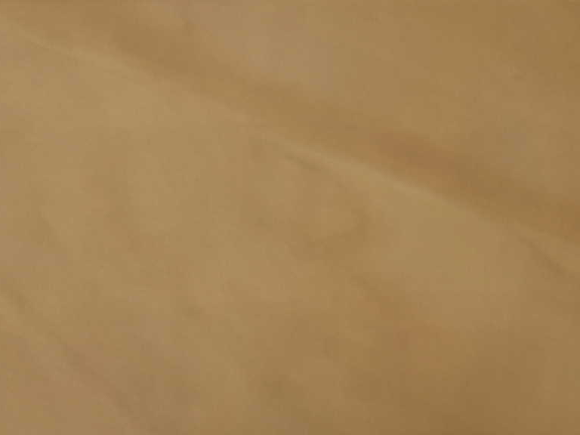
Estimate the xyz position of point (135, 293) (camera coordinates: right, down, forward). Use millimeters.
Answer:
(-31, 15, 180)

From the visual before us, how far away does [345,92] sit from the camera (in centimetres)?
18.2

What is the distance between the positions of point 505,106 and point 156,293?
79mm

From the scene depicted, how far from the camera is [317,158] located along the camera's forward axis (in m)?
0.181

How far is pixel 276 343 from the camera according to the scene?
0.181 m

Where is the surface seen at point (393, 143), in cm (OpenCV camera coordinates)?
(2.1, -1.5, 18.2)

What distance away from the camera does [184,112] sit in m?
0.181

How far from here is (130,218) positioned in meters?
0.180

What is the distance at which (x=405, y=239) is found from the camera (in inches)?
7.16

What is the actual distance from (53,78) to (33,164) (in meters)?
0.018

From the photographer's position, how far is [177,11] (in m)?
0.181

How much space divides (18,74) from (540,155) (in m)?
0.105

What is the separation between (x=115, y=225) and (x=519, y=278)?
81 mm

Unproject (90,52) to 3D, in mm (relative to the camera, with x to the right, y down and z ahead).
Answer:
(-40, -33, 180)

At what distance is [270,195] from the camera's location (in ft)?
0.594

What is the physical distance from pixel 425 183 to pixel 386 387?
41 mm

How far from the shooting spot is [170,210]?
0.592 ft
